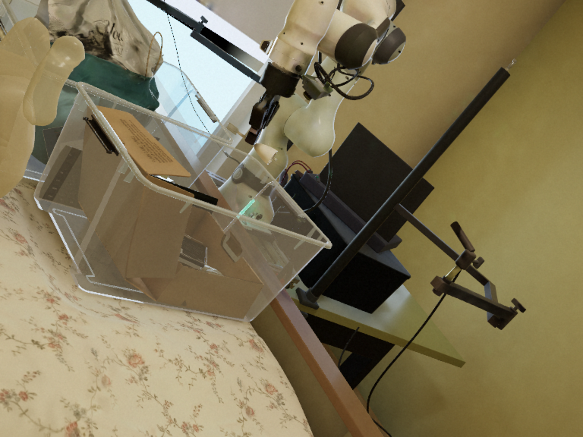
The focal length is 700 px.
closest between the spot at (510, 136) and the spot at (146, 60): The spot at (146, 60)
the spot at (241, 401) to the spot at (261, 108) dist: 0.58 m
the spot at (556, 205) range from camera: 2.93 m
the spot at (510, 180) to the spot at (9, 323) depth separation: 2.06 m
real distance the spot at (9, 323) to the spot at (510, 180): 2.50 m
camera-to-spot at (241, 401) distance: 1.34 m
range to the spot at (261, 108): 1.44 m
